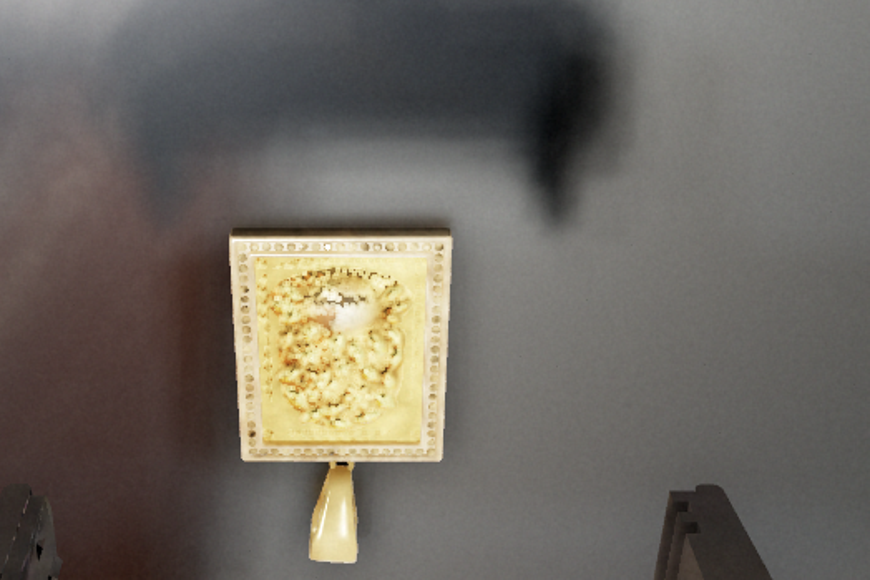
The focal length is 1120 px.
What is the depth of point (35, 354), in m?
0.206
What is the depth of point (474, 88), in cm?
18.2
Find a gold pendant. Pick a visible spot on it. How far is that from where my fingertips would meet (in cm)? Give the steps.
Where the fingertips would meet: at (362, 533), depth ≈ 15.3 cm
Gold pendant: at (314, 388), depth ≈ 20.4 cm
Forward = object depth - fingertip depth = 20.4 - 15.3 = 5.1 cm
Right of the fingertips ≈ -0.8 cm
Down from the fingertips ≈ -1.3 cm
Distance = sqrt(forward^2 + right^2 + down^2) = sqrt(5.1^2 + (-0.8)^2 + (-1.3)^2) = 5.3 cm
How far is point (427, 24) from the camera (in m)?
0.177
